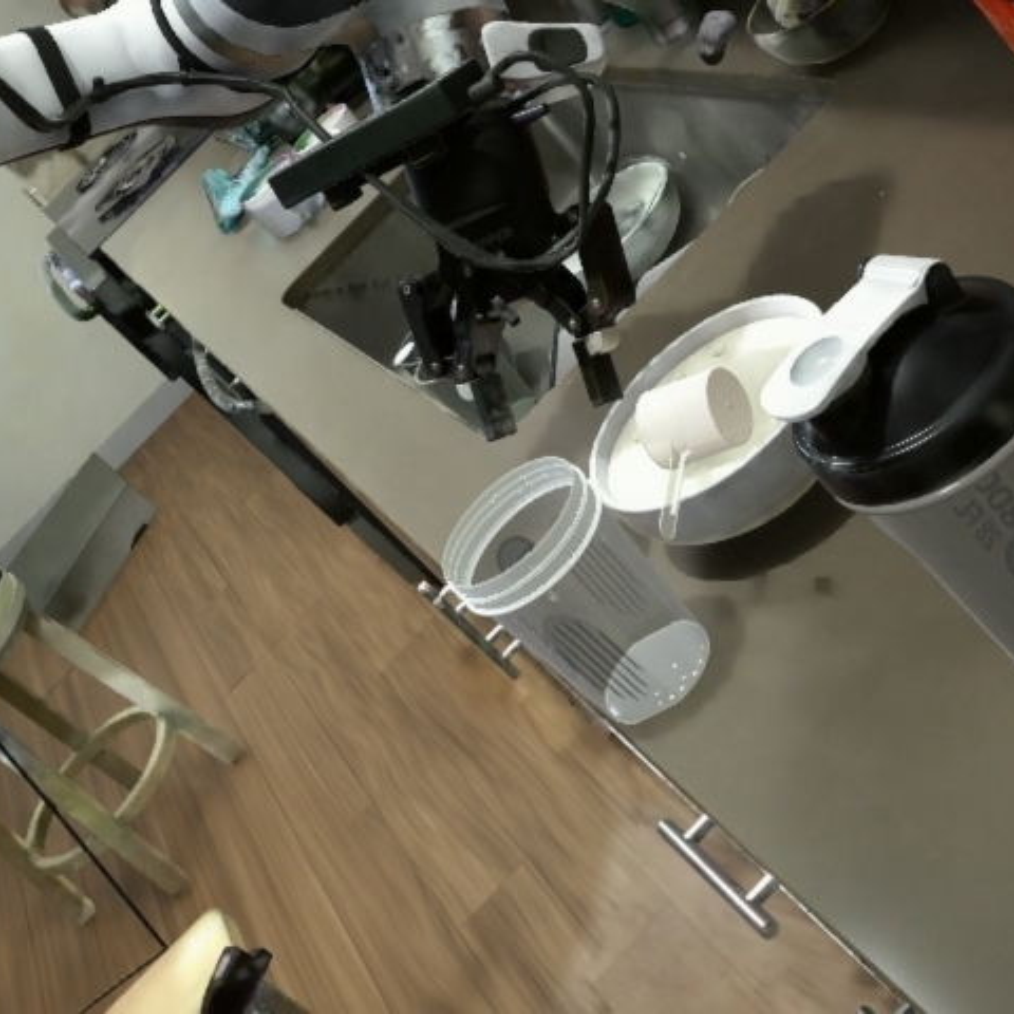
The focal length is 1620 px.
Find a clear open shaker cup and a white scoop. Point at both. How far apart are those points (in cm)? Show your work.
Clear open shaker cup: at (579, 622), depth ≈ 82.8 cm
White scoop: at (670, 429), depth ≈ 87.5 cm
Offset in the image plane ≈ 11.3 cm
Depth offset = 87.5 - 82.8 = 4.7 cm
Straight-line distance = √(offset in the image plane² + depth offset²) = √(11.3² + 4.7²) = 12.2 cm
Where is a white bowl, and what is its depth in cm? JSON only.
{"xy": [740, 486], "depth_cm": 85.7}
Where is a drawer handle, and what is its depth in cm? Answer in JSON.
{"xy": [734, 888], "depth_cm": 91.9}
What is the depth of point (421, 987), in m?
2.398
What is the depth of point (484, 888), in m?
2.456
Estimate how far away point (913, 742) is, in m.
0.734
